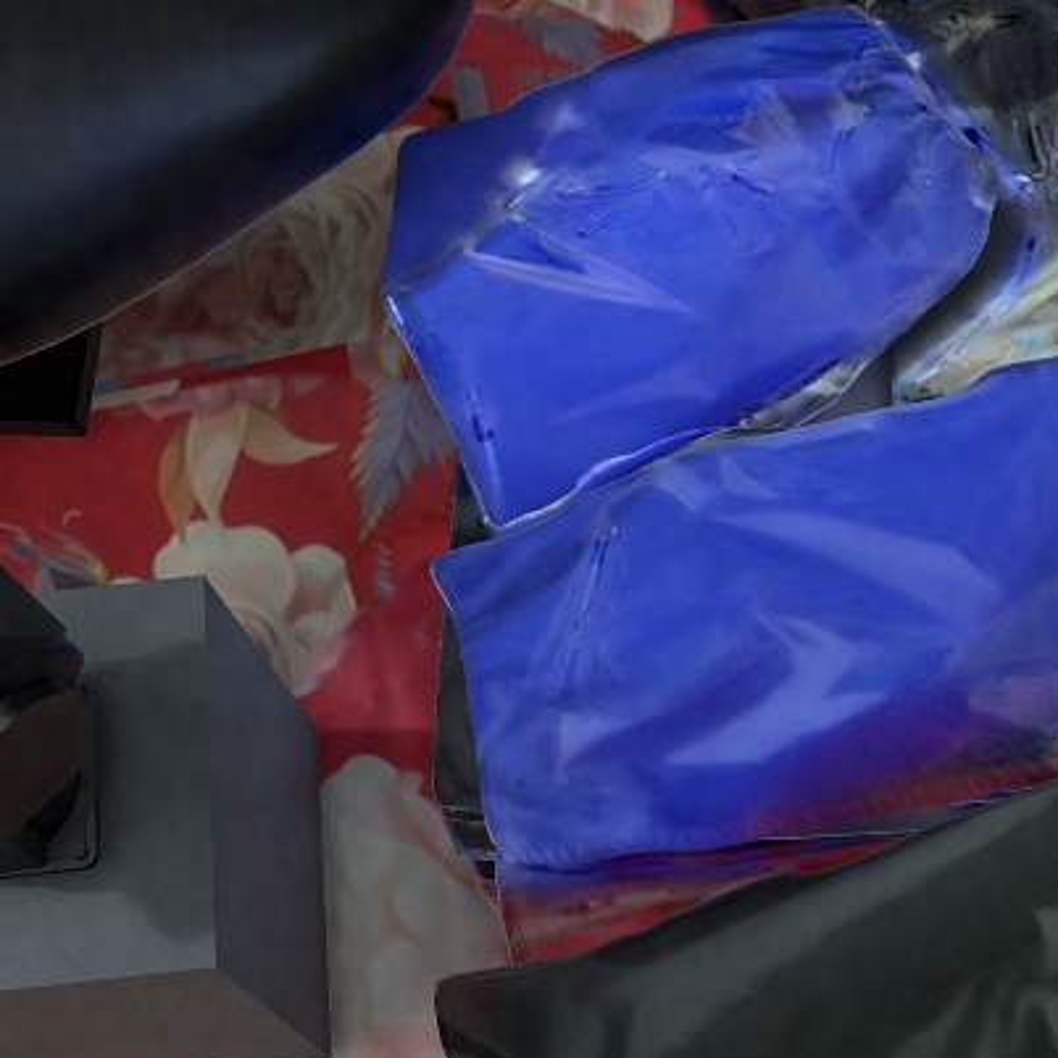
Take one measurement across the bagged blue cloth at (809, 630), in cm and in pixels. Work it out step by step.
True span ≈ 14.1 cm
Opposite edges: (767, 434), (850, 820)
Span in pixels = √((850 − 767)² + (820 − 434)²) = 395 px
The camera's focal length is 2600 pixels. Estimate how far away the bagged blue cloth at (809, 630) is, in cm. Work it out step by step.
Depth = focal length × true span / span in pixels = 2600 × 14.1 / 395 = 92.8 cm
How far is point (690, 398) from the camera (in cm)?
96.4
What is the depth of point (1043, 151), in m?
1.02
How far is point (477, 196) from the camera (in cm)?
100.1
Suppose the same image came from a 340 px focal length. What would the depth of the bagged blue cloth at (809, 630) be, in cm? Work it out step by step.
Depth = focal length × true span / span in pixels = 340 × 14.1 / 395 = 12.1 cm
